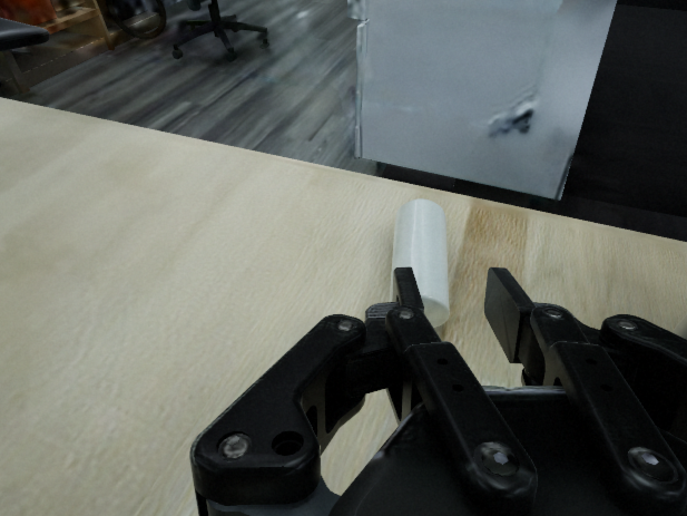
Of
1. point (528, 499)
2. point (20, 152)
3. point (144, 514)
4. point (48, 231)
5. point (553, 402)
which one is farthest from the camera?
point (20, 152)

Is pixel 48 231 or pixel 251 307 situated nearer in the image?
pixel 251 307

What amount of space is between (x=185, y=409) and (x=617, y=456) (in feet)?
0.615

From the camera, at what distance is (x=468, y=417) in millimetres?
79

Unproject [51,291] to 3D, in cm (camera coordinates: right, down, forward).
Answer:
(-17.4, 2.0, 26.0)

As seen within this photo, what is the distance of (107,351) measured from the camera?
0.231 m

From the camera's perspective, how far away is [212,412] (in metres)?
0.206

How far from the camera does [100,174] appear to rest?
0.343m

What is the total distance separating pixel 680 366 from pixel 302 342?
0.096 meters

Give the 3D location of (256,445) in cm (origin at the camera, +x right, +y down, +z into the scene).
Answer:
(-1.6, 3.5, 8.1)

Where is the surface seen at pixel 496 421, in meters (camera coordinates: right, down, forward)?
(0.029, 0.030, 0.078)

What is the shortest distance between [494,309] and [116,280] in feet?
0.737

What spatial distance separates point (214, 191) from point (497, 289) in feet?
0.789

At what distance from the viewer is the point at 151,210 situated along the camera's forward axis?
0.311 meters

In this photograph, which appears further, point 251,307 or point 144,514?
point 251,307

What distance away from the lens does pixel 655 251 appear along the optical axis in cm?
27.2

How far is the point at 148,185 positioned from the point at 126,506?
228 mm

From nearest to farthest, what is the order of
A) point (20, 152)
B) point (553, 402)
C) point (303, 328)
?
1. point (553, 402)
2. point (303, 328)
3. point (20, 152)

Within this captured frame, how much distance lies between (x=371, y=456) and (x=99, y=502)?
114 millimetres

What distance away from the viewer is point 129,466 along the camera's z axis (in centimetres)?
19.1

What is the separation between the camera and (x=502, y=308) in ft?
0.490

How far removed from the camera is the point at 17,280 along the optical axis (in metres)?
0.267

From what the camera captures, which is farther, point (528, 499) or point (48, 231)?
point (48, 231)
